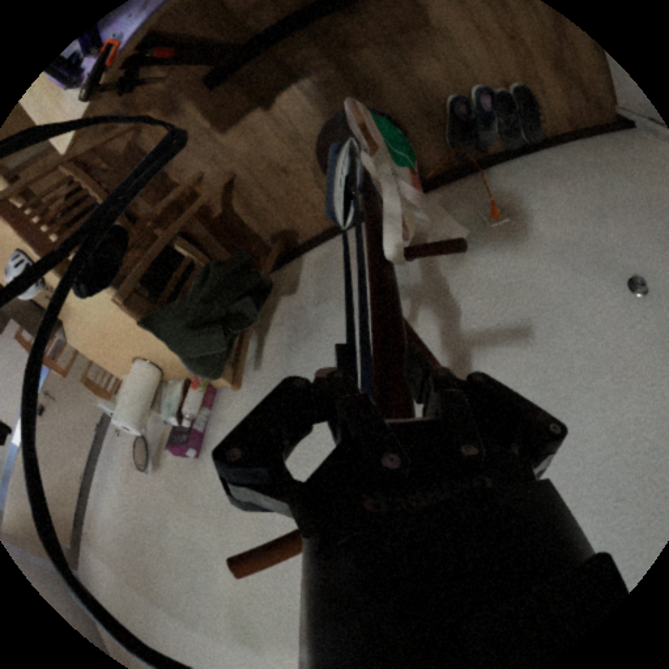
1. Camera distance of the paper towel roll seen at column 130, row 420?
0.774 meters
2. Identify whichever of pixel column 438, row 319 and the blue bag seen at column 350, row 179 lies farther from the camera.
Pixel column 438, row 319
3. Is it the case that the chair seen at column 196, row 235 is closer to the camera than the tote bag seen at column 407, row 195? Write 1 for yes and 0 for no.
0
